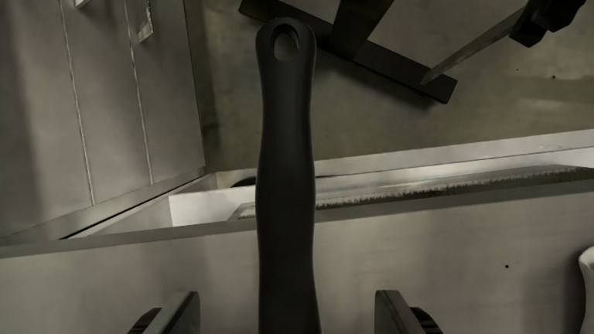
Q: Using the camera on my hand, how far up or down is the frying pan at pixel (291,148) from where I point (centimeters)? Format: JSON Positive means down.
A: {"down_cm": -5.2}
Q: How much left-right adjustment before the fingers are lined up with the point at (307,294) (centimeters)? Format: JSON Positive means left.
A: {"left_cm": -0.8}
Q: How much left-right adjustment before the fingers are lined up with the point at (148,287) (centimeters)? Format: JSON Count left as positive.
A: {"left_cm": 9.0}
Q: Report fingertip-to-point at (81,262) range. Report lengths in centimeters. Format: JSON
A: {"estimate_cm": 18.2}
